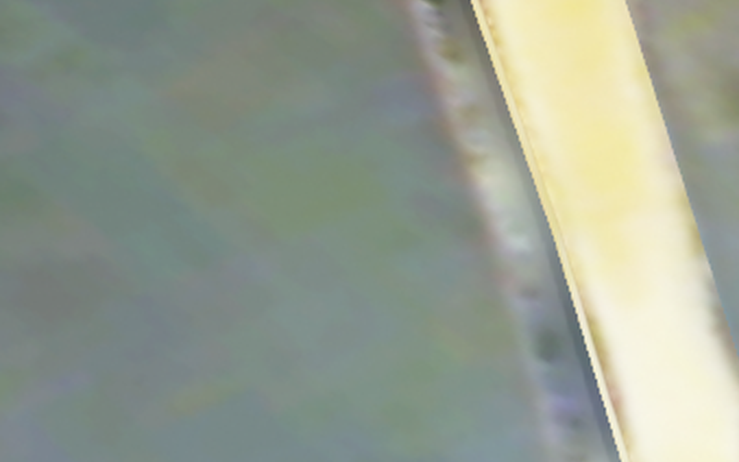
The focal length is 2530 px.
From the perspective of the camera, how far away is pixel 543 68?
35.8 centimetres

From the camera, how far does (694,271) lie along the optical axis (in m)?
0.345

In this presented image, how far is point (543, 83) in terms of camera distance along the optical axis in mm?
357

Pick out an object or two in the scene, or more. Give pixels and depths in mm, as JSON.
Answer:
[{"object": "wooden spatula", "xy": [602, 168], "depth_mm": 351}]

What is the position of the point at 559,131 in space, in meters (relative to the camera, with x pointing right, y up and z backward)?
(0.026, 0.014, -0.354)

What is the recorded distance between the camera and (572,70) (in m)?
0.358

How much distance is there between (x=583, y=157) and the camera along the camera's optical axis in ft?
1.155

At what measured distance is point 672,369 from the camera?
13.29 inches

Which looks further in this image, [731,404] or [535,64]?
[535,64]

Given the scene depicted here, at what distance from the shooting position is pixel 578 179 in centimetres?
35.0

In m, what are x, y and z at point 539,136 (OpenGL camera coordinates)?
(0.024, 0.013, -0.353)

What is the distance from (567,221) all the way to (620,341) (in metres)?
0.019

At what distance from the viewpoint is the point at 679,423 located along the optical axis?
33.4cm

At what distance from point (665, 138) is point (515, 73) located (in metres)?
0.023

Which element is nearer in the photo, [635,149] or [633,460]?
[633,460]
